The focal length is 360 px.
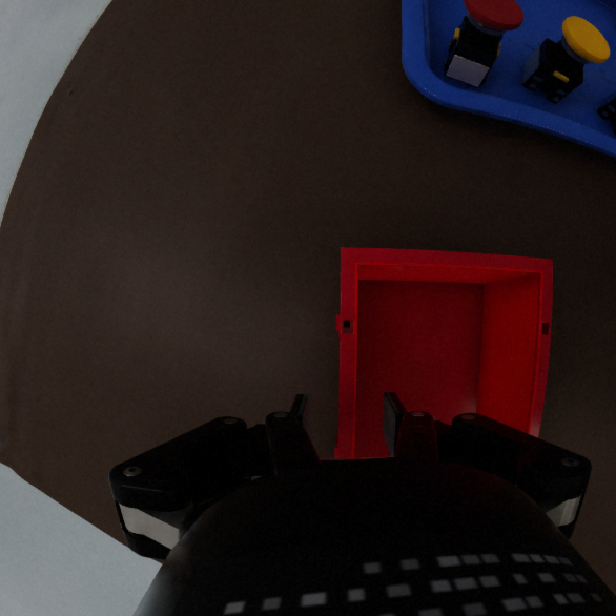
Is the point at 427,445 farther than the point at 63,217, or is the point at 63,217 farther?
the point at 63,217

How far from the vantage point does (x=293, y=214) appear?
0.783 ft

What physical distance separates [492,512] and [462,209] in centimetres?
23.6

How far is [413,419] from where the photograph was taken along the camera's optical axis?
0.121 metres

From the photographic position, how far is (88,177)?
9.85 inches

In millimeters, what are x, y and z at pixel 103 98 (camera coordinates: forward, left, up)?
(247, 185, 188)

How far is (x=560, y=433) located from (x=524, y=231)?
0.167 m

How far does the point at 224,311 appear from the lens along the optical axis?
0.244 m

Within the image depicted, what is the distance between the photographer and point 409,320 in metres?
0.229

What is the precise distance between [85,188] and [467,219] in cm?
30.2

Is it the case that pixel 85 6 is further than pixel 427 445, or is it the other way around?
pixel 85 6

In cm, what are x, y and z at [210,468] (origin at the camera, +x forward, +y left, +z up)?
(11.9, 3.6, -5.8)

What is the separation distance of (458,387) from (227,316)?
16.8 centimetres

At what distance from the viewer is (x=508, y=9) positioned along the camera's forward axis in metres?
0.143

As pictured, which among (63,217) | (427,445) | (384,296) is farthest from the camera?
(63,217)

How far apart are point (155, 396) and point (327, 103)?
9.95 inches

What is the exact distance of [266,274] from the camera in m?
0.242

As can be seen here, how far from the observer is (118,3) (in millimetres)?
244

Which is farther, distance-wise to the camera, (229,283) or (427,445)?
(229,283)

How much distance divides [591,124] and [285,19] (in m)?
0.276

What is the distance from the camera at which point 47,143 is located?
253 millimetres

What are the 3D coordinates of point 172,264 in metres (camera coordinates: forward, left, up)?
(0.246, 0.098, 0.032)

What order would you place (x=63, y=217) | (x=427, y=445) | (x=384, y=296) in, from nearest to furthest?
(x=427, y=445) < (x=384, y=296) < (x=63, y=217)
